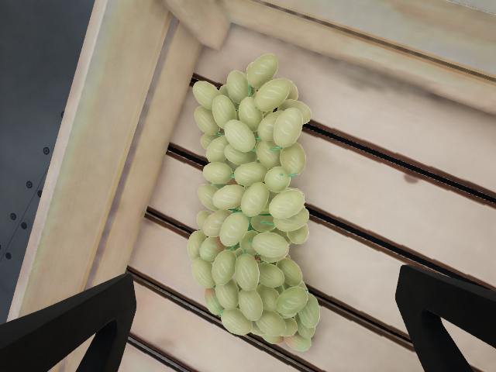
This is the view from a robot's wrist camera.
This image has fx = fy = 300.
To reach the spot at pixel (x=20, y=139), the hand has to go left.
The spot at pixel (x=462, y=278) lies roughly 24.8 centimetres from the fingertips.
By my estimate, the spot at pixel (x=173, y=157) is 30.9 centimetres from the camera.
The spot at pixel (x=20, y=139) lies ahead of the gripper tips, along the gripper axis, by 27.3 centimetres.
With respect to the fingers, the spot at pixel (x=173, y=157) is located on the left.
